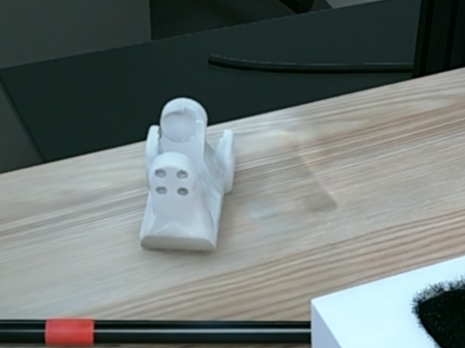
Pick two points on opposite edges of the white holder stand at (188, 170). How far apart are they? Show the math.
True span ≈ 7.2 cm
Edge pixels: (184, 248), (193, 101)
Span in the image = sqrt((193 - 184)^2 + (248 - 101)^2) = 147 px
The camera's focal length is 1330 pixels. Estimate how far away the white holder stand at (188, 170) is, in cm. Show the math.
Distance = focal length * true span / span in the image = 1330 * 7.2 / 147 = 65.1 cm
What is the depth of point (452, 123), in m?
0.769
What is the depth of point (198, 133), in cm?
65.9
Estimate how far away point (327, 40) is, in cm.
125.6
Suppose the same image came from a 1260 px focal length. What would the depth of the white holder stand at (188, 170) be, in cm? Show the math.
Distance = focal length * true span / span in the image = 1260 * 7.2 / 147 = 61.7 cm
